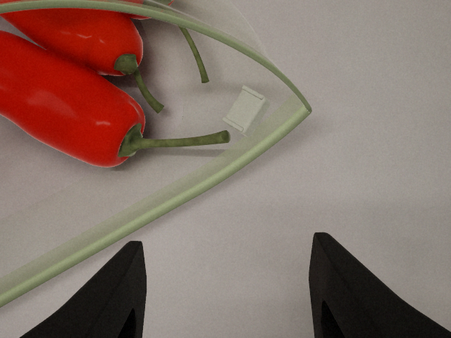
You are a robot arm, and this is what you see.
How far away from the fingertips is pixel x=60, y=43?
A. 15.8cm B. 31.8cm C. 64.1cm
A
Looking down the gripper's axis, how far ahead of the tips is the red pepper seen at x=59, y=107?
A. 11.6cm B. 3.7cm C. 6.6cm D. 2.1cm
A
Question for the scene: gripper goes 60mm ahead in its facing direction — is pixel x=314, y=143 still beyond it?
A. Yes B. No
A
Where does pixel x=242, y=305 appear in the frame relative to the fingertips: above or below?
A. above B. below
B
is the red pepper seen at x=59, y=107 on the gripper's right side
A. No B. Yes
A
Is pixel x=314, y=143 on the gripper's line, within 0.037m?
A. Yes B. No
B
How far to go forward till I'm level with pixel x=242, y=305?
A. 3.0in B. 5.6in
A
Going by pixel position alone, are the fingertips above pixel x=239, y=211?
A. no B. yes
A
